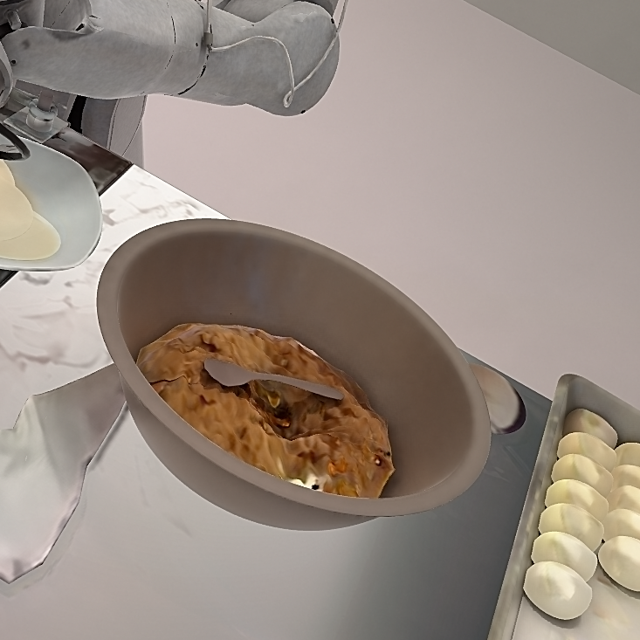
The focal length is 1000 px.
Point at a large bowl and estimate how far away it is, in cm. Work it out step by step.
Pixel: (450, 426)
Opposite edges: (97, 289), (476, 478)
Span in pixels = √((476 − 97)² + (478 − 289)²) = 424 px
Actual span ≈ 27.7 cm
Depth = focal length × actual span ÷ span in pixels = 1000 × 27.7 ÷ 424 = 65.3 cm
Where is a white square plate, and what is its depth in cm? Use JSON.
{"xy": [64, 185], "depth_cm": 85.1}
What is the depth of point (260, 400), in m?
0.731
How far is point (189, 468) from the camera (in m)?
0.628
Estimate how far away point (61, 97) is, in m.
1.121
